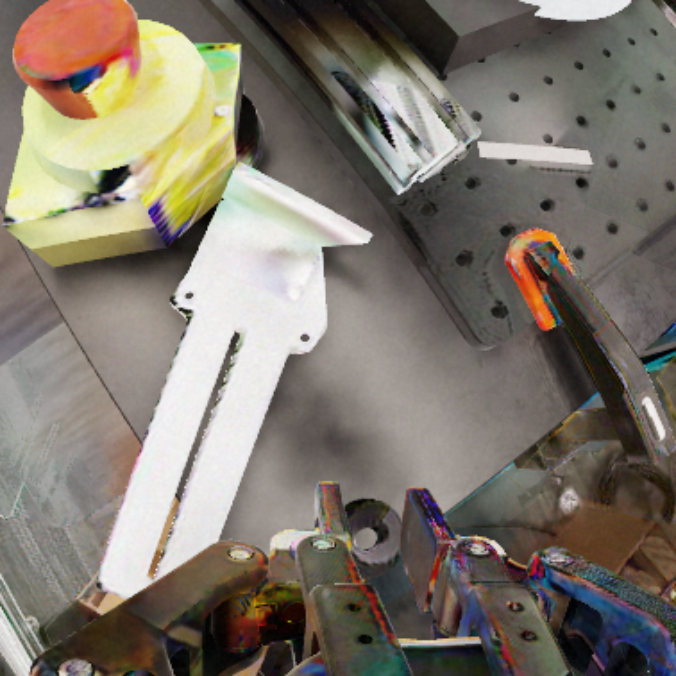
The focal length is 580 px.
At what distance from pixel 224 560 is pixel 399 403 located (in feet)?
0.445

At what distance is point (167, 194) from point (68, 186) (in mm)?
35

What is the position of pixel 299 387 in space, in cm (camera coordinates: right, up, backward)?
(-1.5, -2.0, -23.0)

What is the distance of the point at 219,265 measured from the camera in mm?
230

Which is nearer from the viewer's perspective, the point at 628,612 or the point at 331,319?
the point at 628,612

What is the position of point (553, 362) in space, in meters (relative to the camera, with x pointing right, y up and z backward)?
(0.096, -0.009, -0.245)

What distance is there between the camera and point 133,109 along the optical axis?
0.172 m

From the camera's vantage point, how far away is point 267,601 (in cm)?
10.9

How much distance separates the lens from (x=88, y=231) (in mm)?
200

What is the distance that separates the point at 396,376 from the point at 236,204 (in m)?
0.097

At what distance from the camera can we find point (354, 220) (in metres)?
0.245

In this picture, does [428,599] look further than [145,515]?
No

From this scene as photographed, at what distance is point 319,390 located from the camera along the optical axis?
0.758 ft

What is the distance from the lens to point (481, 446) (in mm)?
235

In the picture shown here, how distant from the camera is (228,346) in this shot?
0.743ft

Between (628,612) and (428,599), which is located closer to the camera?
(628,612)

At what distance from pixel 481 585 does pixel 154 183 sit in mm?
158
